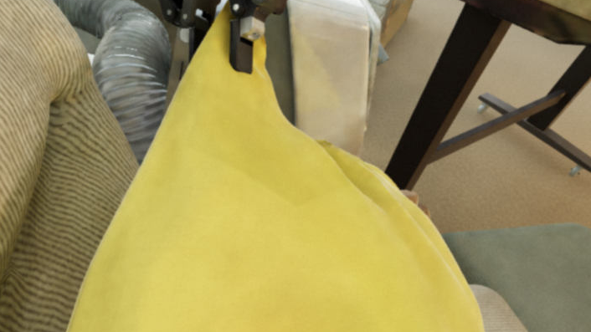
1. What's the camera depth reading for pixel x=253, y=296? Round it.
15 cm
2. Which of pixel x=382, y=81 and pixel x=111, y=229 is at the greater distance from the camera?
pixel x=382, y=81
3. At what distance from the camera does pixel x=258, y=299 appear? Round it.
15 cm
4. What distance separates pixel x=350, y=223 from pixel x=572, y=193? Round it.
174 cm
